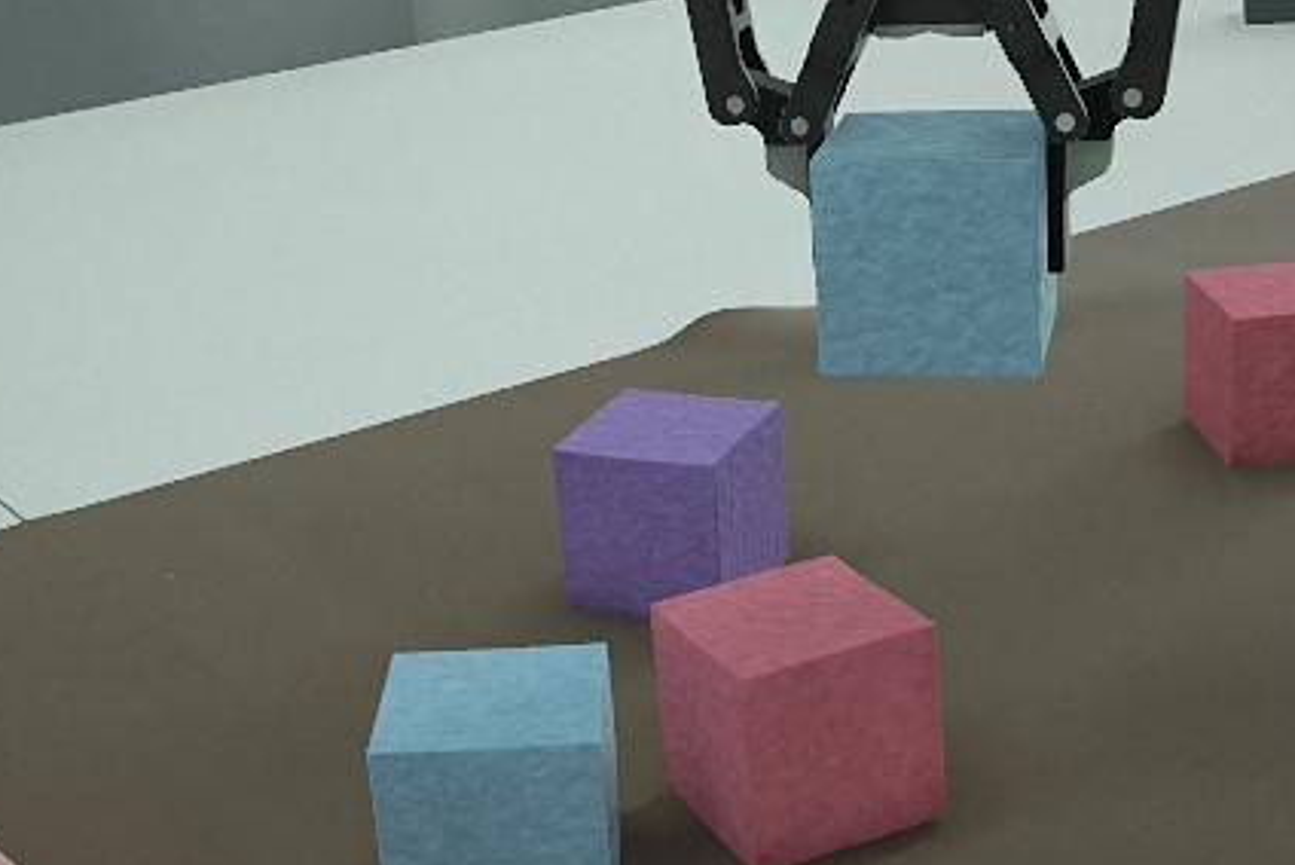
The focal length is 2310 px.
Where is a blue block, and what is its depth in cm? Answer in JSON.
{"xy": [933, 291], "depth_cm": 63.2}
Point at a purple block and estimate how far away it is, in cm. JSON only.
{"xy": [630, 545], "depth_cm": 80.5}
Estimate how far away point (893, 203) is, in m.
0.63
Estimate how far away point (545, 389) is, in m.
1.04
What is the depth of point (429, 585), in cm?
85.4
